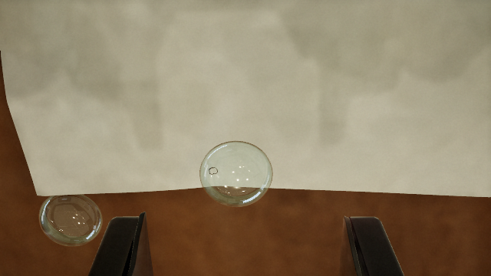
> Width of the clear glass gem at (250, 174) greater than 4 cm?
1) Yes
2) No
2
